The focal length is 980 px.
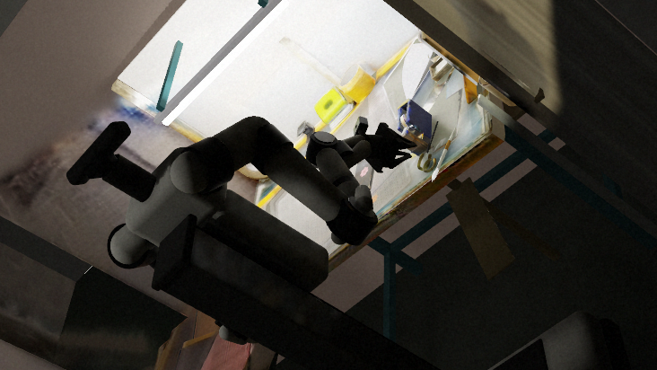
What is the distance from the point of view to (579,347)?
7.805 ft

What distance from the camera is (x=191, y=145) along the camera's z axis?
1862 mm

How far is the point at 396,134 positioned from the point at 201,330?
5.267ft

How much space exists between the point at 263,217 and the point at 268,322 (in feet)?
0.721

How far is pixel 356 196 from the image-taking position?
76.24 inches

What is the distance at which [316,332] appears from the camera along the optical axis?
77.43 inches

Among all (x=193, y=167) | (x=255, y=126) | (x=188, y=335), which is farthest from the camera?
(x=188, y=335)

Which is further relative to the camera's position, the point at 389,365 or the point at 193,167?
the point at 389,365

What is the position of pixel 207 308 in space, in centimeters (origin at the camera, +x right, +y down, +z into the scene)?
(-23.6, 24.1, 191.8)

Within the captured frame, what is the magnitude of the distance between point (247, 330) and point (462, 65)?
0.866 m

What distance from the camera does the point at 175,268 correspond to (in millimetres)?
1840

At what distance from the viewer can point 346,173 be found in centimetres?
204.6

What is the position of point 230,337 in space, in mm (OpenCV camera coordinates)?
(-214, 332, 2138)

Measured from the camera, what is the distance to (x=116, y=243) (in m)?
2.021

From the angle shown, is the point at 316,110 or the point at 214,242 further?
the point at 316,110

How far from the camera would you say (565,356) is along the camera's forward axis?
2.399 m

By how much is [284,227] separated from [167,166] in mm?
284
